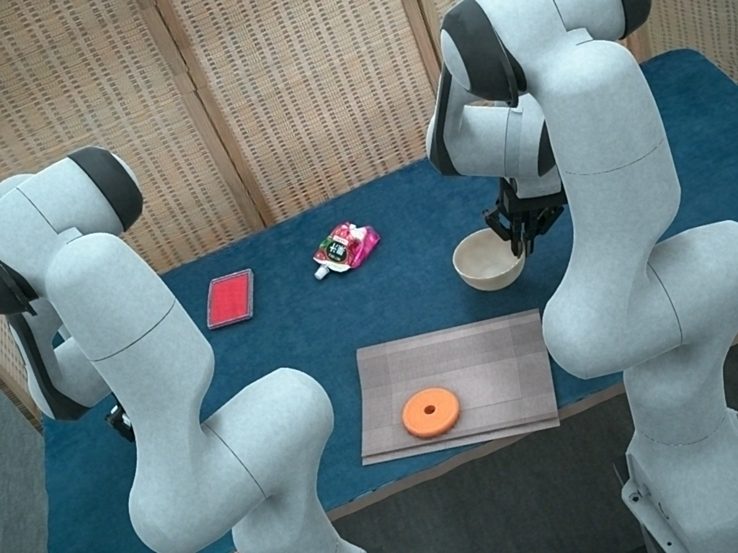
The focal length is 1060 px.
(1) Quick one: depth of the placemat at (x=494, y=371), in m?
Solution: approximately 1.62 meters
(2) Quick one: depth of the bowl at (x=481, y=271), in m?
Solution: approximately 1.75 meters
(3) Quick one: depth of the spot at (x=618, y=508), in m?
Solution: approximately 2.19 meters
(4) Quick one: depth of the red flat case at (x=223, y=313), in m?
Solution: approximately 1.91 meters
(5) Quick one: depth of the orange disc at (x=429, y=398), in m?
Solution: approximately 1.61 meters
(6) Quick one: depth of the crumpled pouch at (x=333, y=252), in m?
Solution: approximately 1.92 meters
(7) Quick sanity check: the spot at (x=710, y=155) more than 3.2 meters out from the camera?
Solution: no
